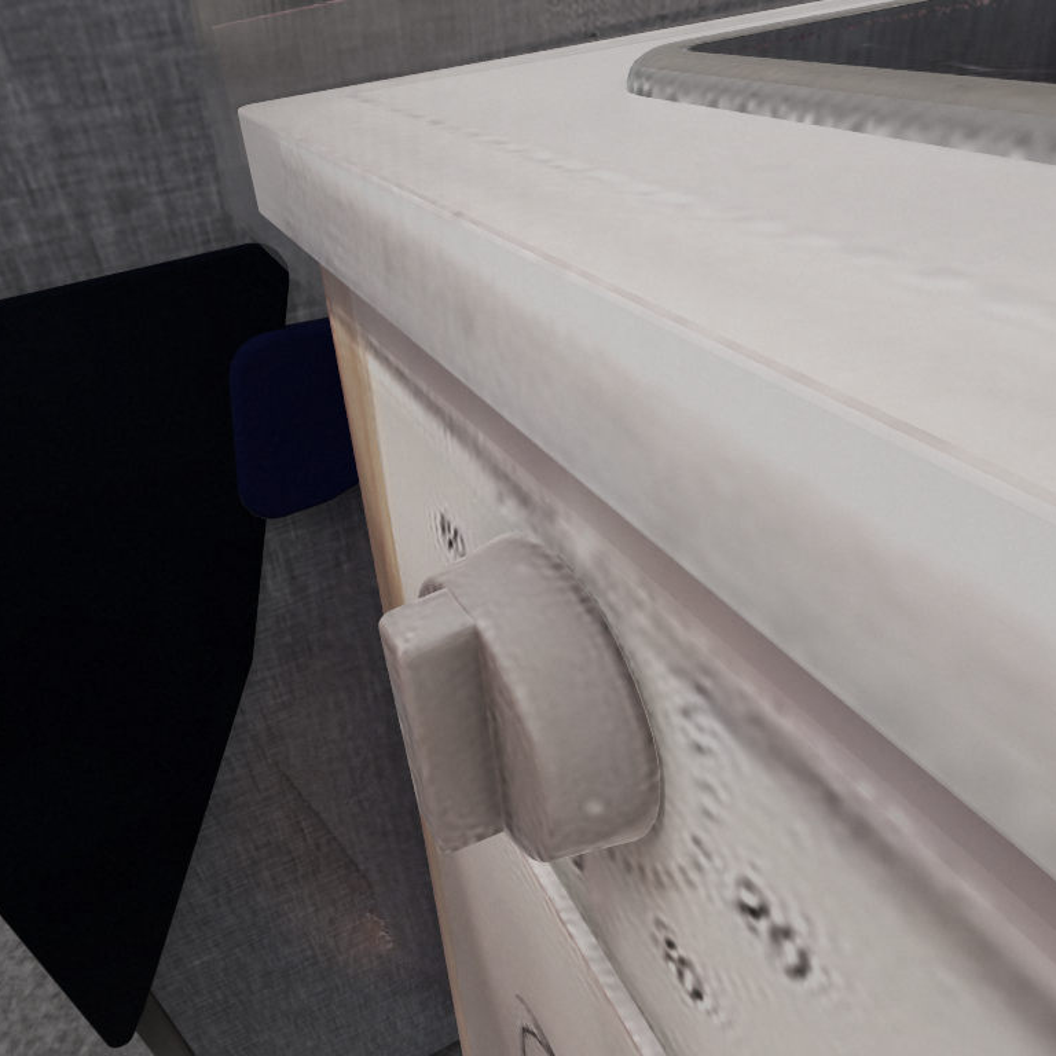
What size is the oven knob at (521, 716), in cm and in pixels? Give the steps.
True size ≈ 3.8 cm
Edges: (479, 547), (557, 859)
Apparent size = √((557 - 479)² + (859 - 547)²) = 322 px
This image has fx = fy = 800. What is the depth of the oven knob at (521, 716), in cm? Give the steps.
Depth = focal length × true size / apparent size = 800 × 3.8 / 322 = 9.4 cm
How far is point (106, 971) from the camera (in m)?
0.38
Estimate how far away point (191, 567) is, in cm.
28.1
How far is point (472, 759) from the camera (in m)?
0.10
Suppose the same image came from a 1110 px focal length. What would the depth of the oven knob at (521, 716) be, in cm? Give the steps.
Depth = focal length × true size / apparent size = 1110 × 3.8 / 322 = 13.1 cm
